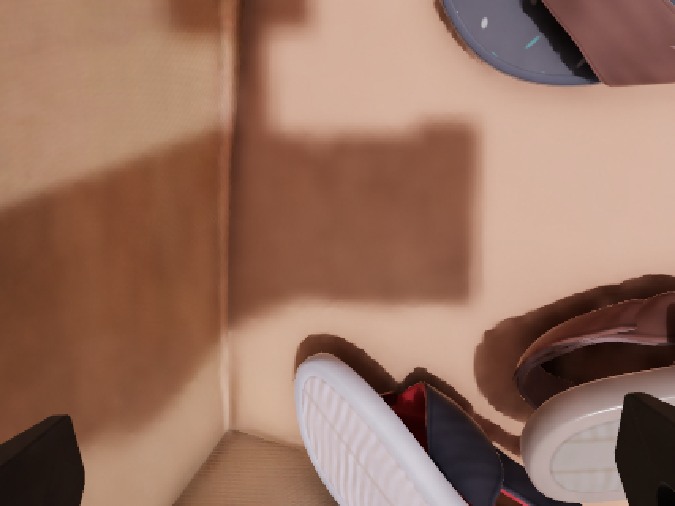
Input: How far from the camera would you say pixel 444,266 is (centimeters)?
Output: approximately 27.5 cm
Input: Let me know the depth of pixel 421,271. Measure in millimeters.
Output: approximately 279 mm
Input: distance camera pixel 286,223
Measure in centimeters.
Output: approximately 28.9 cm
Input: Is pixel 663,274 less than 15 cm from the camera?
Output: no
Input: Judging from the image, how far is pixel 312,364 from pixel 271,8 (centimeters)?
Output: approximately 13.7 cm
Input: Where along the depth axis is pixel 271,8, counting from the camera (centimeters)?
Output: approximately 25.8 cm
